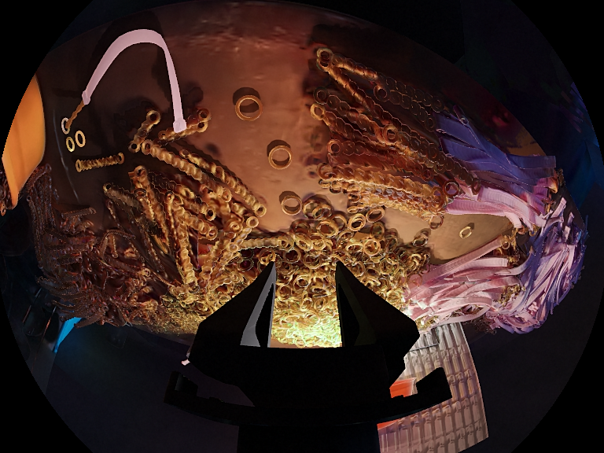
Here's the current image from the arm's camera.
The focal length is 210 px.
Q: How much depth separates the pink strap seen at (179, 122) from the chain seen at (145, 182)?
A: 4.2 cm
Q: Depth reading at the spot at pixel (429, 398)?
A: 4.4 cm
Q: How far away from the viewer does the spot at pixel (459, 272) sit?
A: 36.6 cm
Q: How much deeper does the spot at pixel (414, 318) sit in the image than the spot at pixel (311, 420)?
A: 34.5 cm
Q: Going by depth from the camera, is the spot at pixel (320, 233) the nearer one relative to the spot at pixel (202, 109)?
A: no
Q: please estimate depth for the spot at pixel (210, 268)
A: 29.5 cm
